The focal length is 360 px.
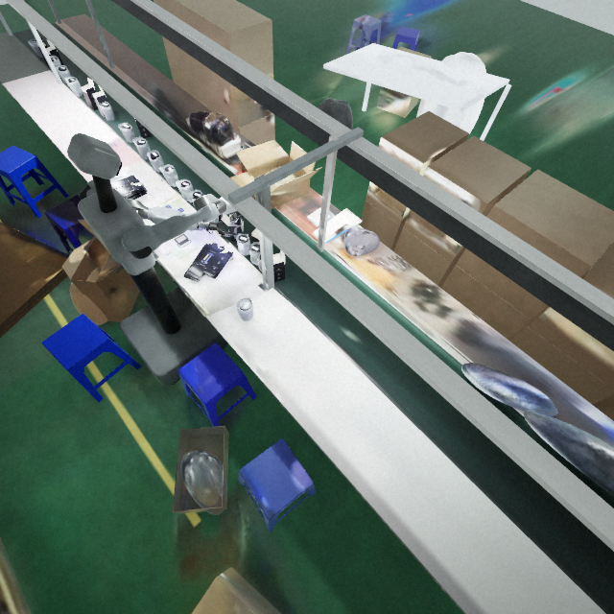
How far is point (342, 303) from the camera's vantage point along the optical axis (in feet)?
4.080

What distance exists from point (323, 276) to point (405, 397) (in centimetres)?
92.7

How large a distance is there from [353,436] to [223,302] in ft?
3.378

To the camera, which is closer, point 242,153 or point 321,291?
point 321,291

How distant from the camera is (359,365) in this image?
1934mm

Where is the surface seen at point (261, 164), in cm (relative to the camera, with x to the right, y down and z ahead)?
(-32.4, -101.3, 253.4)

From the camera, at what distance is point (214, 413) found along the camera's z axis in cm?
226.1

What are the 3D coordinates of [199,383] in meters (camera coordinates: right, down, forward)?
(-0.652, 0.461, 2.155)

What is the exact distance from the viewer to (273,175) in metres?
1.522

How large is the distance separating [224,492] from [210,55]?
2660mm

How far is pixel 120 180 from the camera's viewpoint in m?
2.478

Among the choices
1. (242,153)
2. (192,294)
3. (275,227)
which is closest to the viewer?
(275,227)

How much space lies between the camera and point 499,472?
1.681 meters

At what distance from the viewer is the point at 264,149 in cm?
253.7

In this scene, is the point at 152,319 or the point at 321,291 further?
the point at 152,319

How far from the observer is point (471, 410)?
1052mm

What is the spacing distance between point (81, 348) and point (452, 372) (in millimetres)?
2179
